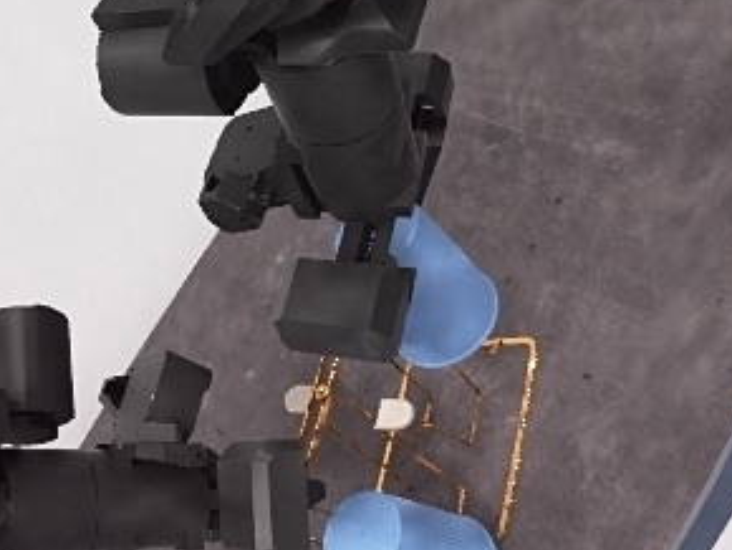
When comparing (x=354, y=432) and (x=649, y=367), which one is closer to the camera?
(x=649, y=367)

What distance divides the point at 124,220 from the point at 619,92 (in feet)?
2.232

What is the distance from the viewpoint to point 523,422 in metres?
0.543

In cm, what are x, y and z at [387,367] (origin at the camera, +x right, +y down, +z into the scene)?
(2.1, 9.1, 67.3)

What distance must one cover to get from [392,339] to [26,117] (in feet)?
2.382

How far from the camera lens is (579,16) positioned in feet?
2.510

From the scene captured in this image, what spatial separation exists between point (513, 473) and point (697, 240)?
24.4cm

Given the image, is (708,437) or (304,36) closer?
(304,36)

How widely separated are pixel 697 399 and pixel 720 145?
0.240m

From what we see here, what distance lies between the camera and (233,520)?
12.43 inches

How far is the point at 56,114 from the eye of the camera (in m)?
0.845

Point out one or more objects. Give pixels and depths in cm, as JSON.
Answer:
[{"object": "gold cup rack", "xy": [402, 417], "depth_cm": 43.5}]

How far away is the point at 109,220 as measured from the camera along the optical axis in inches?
36.69

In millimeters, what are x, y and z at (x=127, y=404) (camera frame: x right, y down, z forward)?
(-137, 75, 375)

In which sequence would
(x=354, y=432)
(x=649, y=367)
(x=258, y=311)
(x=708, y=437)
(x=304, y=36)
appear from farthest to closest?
1. (x=258, y=311)
2. (x=354, y=432)
3. (x=649, y=367)
4. (x=708, y=437)
5. (x=304, y=36)

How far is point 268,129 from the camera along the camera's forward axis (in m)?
0.347

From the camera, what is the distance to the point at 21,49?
0.791 m

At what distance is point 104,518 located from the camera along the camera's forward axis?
31.2cm
